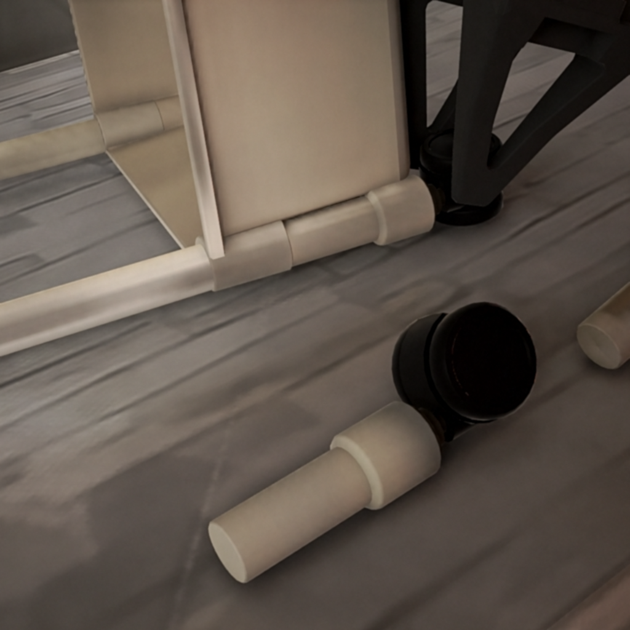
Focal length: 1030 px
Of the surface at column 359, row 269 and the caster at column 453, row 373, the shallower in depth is the caster at column 453, row 373.
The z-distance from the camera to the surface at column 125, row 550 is 25.0 centimeters.
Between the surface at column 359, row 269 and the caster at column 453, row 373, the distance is 11.7 centimeters.
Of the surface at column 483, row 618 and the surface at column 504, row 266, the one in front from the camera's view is the surface at column 483, row 618.
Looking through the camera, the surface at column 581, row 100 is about 33.8 centimeters away.
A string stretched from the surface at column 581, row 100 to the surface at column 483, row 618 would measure 18.7 centimeters.
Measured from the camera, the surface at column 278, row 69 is 31.4 centimeters away.
